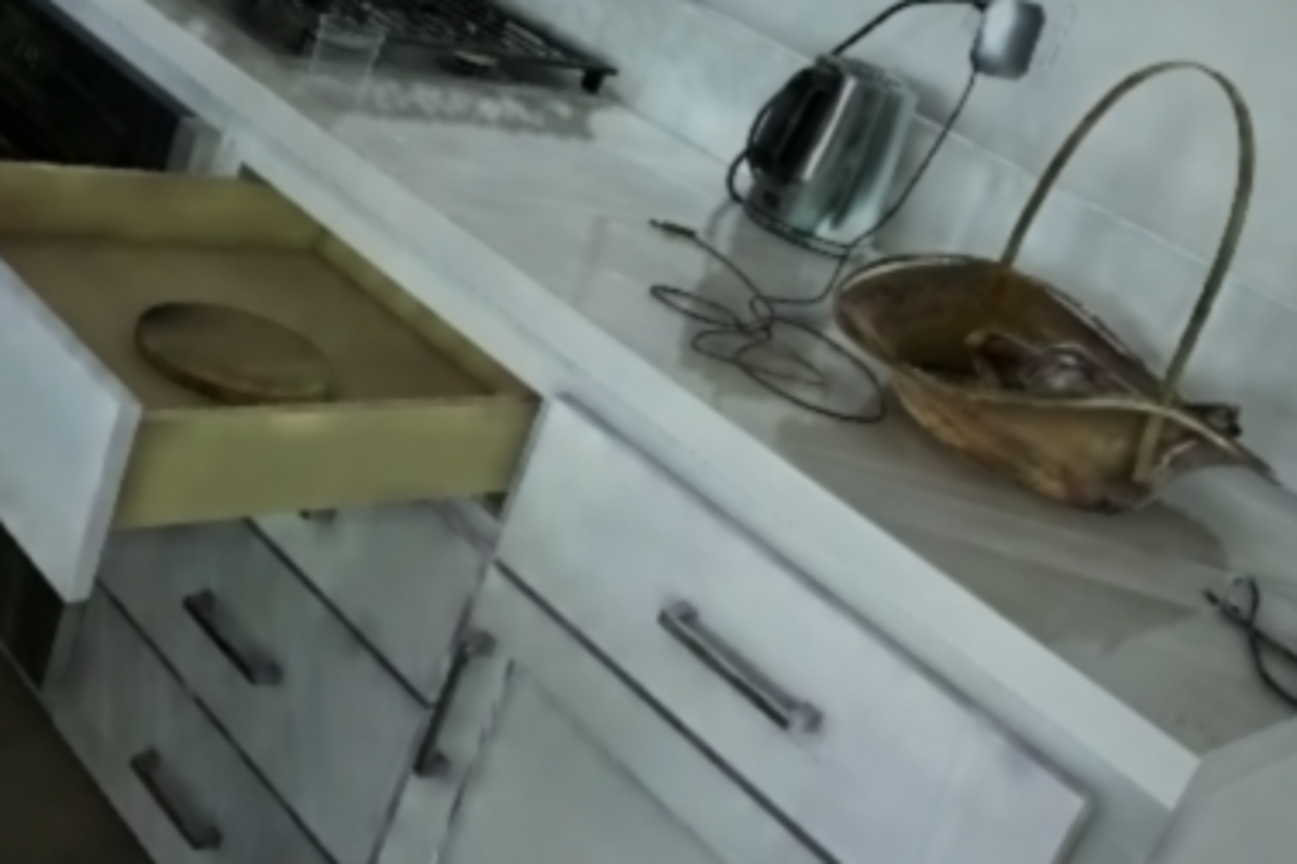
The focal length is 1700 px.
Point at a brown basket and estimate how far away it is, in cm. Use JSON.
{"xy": [1130, 452], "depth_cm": 131.6}
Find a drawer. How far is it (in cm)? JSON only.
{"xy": [648, 566], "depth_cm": 133.4}
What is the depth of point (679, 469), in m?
1.338
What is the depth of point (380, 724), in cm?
156.8
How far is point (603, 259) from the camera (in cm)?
152.2
